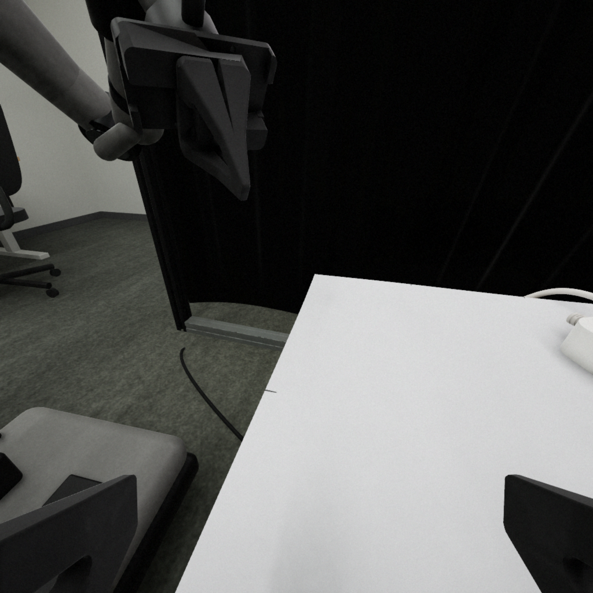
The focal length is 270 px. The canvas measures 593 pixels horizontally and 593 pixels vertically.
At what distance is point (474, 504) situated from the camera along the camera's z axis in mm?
136

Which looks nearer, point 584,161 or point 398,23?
point 398,23

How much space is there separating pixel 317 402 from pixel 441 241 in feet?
3.38

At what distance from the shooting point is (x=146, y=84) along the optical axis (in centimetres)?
16.4

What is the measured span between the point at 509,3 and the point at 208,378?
1.42 m

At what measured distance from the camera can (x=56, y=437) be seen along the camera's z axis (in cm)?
63.3

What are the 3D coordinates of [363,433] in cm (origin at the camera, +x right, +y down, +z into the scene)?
(4.2, 8.6, 16.9)

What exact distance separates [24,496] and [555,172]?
160.0 centimetres

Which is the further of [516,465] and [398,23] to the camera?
[398,23]

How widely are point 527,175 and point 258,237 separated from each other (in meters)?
0.99

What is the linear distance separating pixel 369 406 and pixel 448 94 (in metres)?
0.97

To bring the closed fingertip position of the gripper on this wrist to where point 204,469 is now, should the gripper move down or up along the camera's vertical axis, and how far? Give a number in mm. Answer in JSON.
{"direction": "down", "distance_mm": 443}

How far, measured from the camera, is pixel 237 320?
1.41 m

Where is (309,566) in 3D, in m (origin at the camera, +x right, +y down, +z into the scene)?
(0.006, 0.117, 0.116)

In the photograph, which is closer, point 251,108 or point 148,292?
point 251,108

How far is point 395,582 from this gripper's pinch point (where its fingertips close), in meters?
0.09

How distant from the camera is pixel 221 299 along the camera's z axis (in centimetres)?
153.9

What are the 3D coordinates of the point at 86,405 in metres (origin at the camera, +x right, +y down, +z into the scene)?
(-0.745, 0.385, 0.952)

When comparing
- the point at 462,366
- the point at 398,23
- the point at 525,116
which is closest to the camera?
the point at 462,366

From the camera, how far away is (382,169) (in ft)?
3.07

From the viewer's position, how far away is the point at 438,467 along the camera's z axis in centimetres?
15.1

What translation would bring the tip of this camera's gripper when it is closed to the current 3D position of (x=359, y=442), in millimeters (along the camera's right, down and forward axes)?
(32, 39, 98)

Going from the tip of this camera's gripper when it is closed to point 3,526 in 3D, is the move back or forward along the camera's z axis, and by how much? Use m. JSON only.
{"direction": "back", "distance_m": 0.026}

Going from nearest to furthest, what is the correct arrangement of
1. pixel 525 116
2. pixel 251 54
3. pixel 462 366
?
pixel 251 54 < pixel 462 366 < pixel 525 116

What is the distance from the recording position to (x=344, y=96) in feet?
2.78

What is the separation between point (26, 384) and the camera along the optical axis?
1.03 meters

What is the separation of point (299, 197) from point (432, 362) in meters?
0.99
